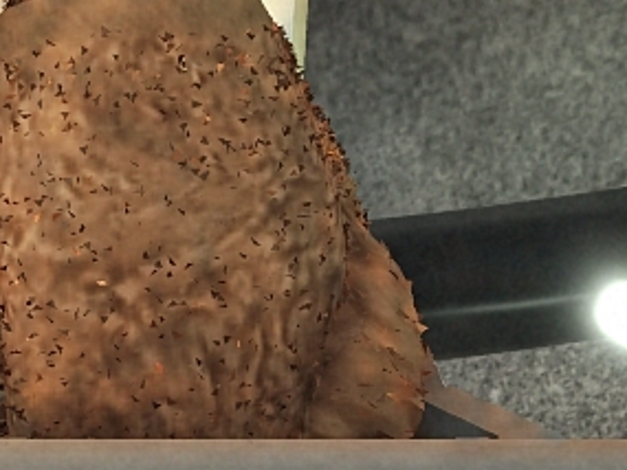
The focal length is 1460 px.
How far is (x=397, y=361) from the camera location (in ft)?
0.58

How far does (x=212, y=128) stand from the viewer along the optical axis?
17.1 cm

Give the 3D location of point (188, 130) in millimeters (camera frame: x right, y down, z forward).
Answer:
(-15, -12, 168)

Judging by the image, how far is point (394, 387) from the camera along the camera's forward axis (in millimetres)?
175

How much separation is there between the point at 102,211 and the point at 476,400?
5.6 centimetres

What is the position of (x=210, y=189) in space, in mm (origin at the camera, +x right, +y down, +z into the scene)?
(-12, -5, 170)

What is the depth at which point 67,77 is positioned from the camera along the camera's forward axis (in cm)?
15.9

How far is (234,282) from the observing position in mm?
173

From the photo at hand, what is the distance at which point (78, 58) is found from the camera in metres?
0.16

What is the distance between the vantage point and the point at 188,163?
0.17m

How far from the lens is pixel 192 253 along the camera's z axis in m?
0.17

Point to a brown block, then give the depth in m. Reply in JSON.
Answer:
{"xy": [179, 253], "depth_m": 0.167}

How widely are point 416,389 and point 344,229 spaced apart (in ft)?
0.09

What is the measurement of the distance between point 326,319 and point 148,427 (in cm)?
2.8
